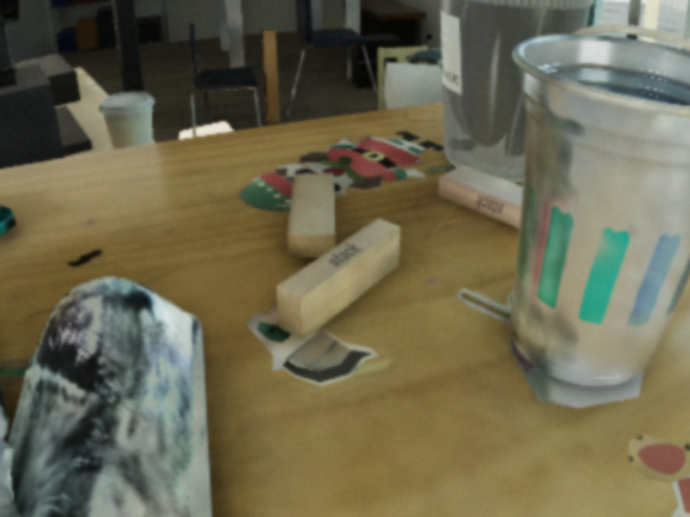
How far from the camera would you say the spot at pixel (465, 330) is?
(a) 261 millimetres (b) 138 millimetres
(a)
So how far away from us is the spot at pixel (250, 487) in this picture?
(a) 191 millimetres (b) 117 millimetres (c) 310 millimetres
(a)
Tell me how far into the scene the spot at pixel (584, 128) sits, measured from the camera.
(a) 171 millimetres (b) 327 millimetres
(a)
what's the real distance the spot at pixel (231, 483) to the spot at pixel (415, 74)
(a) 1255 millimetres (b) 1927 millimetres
(b)
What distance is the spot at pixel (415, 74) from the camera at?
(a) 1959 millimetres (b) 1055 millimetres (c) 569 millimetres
(a)
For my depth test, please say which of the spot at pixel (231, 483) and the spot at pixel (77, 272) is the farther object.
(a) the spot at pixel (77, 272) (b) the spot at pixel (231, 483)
(a)
